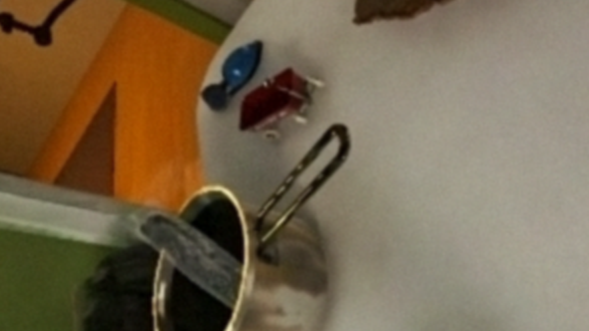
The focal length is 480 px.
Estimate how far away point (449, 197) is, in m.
0.377
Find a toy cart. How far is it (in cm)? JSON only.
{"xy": [287, 95], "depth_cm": 55.2}
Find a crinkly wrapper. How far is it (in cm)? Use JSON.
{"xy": [187, 241], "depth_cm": 48.2}
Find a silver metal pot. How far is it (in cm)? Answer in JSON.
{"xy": [195, 315], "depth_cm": 51.2}
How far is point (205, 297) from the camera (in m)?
0.531
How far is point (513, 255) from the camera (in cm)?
32.6
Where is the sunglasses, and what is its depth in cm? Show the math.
Position in the image: (245, 61)
Edge pixels: (208, 105), (260, 41)
Size in the image = √((260 − 208)² + (105 − 41)²) = 82 px
True size ≈ 12.1 cm
Distance from the camera = focal length × true size ÷ size in the image = 480 × 12.1 ÷ 82 = 70.8 cm
